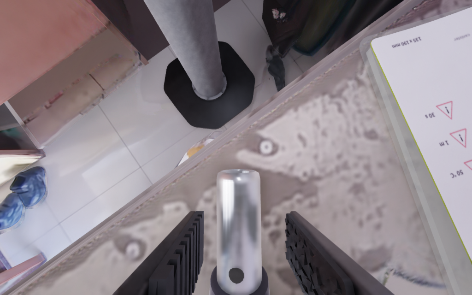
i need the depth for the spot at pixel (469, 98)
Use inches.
~3.3 in
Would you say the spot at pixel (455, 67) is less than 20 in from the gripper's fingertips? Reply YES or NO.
YES
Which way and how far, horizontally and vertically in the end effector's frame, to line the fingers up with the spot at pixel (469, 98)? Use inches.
5.2 in to the right and 2.9 in up
